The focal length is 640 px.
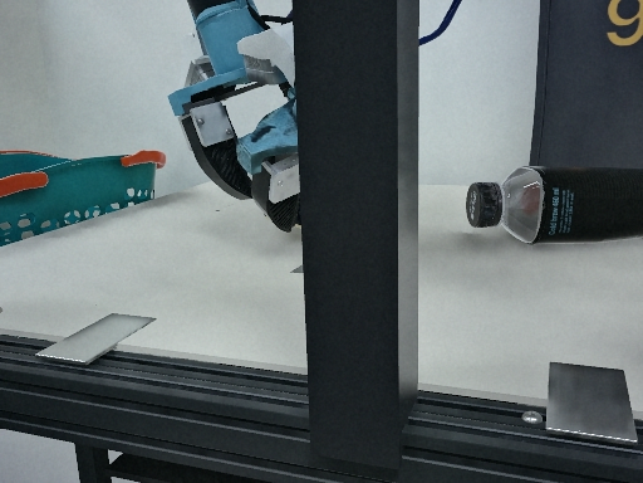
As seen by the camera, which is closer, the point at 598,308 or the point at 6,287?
the point at 598,308

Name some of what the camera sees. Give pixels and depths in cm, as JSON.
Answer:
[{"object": "dark bottle", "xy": [604, 205], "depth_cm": 54.8}]

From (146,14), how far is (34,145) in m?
0.291

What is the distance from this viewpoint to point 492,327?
0.389 m

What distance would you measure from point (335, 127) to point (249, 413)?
0.480 feet

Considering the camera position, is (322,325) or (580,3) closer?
(322,325)

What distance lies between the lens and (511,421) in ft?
0.955

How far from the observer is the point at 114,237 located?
0.656m

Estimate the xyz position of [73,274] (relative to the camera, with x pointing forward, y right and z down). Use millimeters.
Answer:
(529, -204, 27)

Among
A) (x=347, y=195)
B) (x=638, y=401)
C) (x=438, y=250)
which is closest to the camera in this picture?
(x=347, y=195)

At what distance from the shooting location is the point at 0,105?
1000 millimetres

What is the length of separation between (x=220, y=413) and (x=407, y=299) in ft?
0.368

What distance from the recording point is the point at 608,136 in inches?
26.58

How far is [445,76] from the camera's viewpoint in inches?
33.93

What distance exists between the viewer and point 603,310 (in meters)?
0.412

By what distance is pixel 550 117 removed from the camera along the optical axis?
2.317 ft

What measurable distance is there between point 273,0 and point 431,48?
0.787 ft

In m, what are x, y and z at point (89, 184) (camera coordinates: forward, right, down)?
(0.766, -0.276, -0.068)
